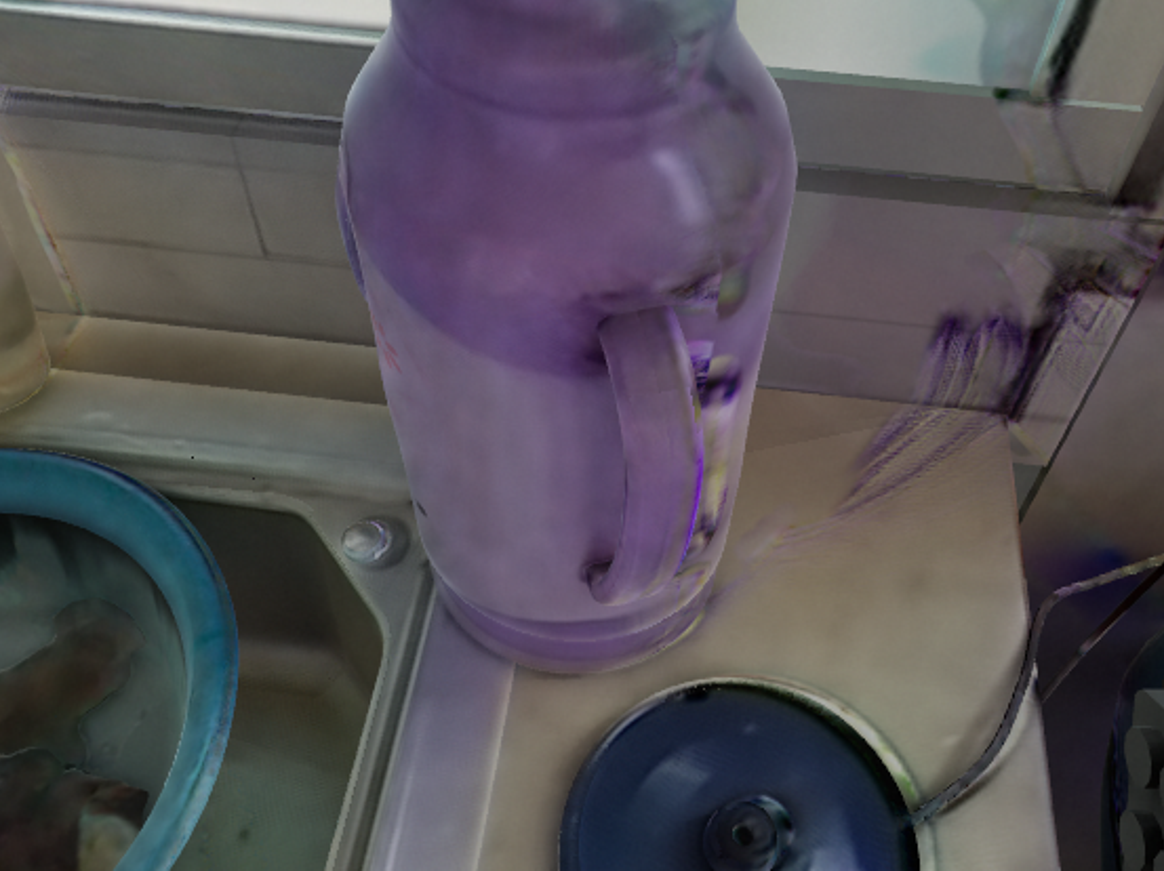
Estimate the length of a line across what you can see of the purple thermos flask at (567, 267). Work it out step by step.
True size ≈ 15.1 cm
Edge pixels: (351, 267), (780, 267)
Size in the image = 780 - 351 = 429 px
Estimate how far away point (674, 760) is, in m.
0.53
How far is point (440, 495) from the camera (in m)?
0.48
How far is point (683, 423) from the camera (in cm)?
35.7
